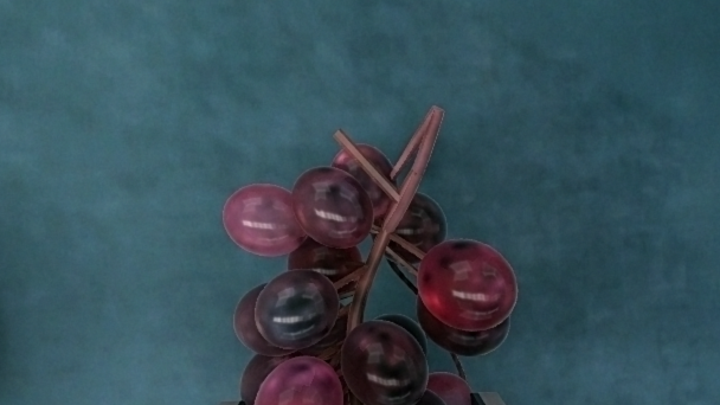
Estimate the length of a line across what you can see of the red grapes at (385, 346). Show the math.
Actual size ≈ 6.5 cm
Edges: (252, 356), (506, 337)
Apparent size = √((506 − 252)² + (356 − 337)²) = 255 px
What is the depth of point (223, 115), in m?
0.19
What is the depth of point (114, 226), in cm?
19.2
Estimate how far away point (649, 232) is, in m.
0.20
